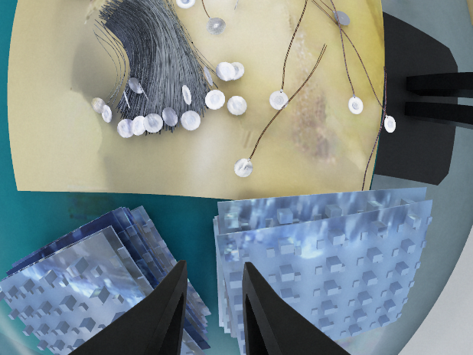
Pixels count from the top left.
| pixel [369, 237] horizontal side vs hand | right |
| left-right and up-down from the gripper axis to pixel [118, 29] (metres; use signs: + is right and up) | (-0.086, +0.141) |
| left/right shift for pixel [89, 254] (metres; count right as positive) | -0.078 |
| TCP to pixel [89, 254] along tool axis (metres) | 0.016 |
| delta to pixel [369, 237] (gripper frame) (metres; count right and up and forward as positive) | (+0.121, -0.017, +0.046) |
